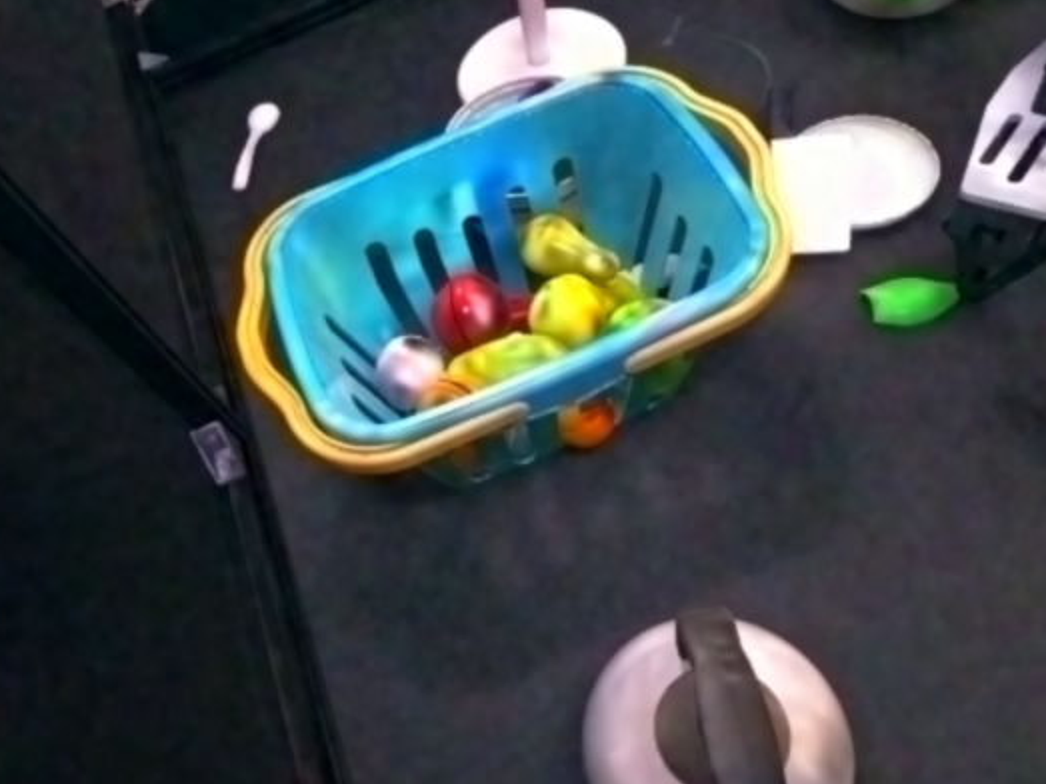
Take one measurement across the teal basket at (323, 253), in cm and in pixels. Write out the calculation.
Actual span ≈ 27.7 cm
Opposite edges: (264, 394), (773, 173)
Span in pixels = √((773 − 264)² + (394 − 173)²) = 555 px
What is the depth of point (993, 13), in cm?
56.5
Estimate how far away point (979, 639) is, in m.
0.39
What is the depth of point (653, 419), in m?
0.47
